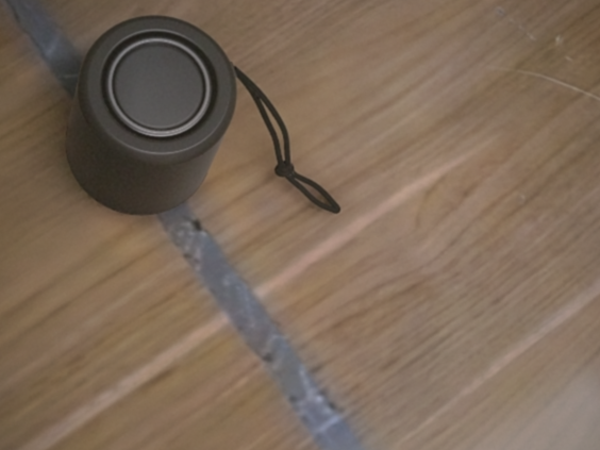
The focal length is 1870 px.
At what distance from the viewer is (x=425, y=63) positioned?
106.6 cm

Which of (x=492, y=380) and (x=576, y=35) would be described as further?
(x=576, y=35)

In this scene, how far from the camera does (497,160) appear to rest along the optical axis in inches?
41.67

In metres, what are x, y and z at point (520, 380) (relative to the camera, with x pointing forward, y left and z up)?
(1.026, -0.121, -0.085)

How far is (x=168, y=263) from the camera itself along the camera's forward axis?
1.01 metres

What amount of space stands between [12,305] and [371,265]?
19.6cm

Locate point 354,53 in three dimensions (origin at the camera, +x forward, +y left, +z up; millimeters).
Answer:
(1060, -31, 97)

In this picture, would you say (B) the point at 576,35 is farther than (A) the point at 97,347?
Yes

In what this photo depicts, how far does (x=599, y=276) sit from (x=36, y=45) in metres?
0.34

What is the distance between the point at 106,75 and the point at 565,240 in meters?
0.29

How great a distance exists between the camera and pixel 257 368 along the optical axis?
1001mm

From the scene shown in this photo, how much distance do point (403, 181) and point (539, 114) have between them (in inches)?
3.65

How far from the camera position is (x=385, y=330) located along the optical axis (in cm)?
101.9

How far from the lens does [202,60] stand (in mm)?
933

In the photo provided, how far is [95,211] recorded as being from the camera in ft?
3.31

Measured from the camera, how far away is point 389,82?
105.9 centimetres
